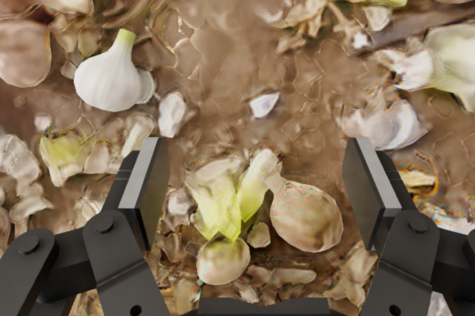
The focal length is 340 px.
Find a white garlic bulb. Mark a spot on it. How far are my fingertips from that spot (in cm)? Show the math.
Where the fingertips would meet: pixel (256, 151), depth ≈ 14.2 cm
White garlic bulb: pixel (112, 68), depth ≈ 24.1 cm
Forward = object depth − fingertip depth = 24.1 − 14.2 = 9.9 cm
Right of the fingertips ≈ -9.8 cm
Down from the fingertips ≈ -4.7 cm
Straight-line distance = √(forward² + right² + down²) = √(9.9² + (-9.8)² + (-4.7)²) = 14.7 cm
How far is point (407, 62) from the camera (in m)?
0.247
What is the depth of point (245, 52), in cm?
26.9
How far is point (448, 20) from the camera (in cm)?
24.7
